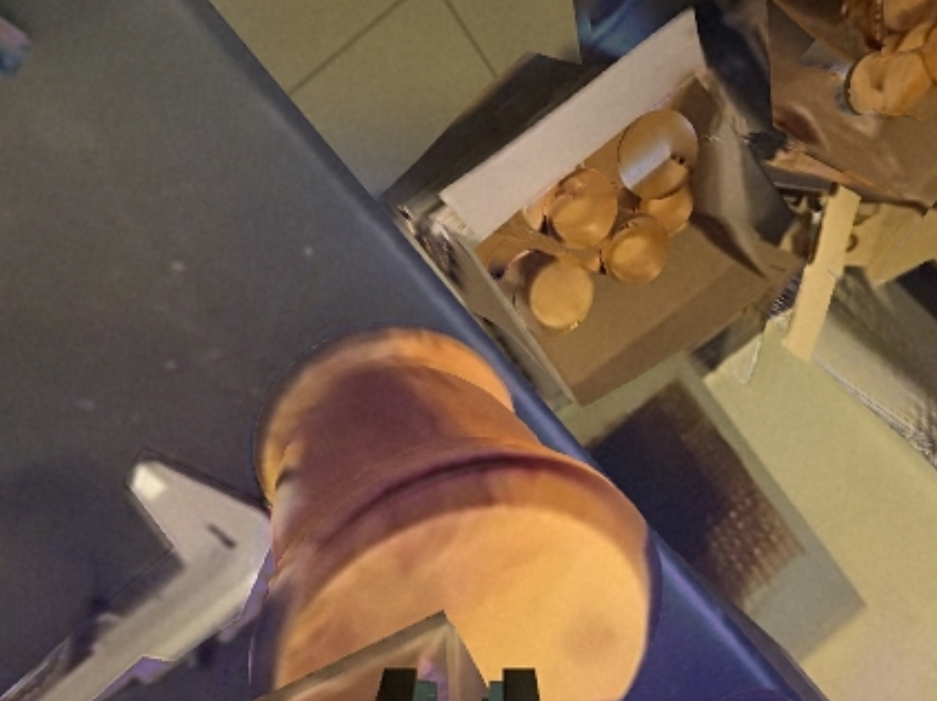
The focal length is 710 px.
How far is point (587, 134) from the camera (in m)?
0.683
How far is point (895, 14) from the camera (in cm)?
81.6
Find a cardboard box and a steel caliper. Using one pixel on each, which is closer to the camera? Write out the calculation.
Cardboard box: pixel (534, 145), depth ≈ 66.7 cm
Steel caliper: pixel (185, 509), depth ≈ 22.1 cm
Depths: 22.1 < 66.7
Closer to the camera: steel caliper
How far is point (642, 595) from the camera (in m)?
0.169
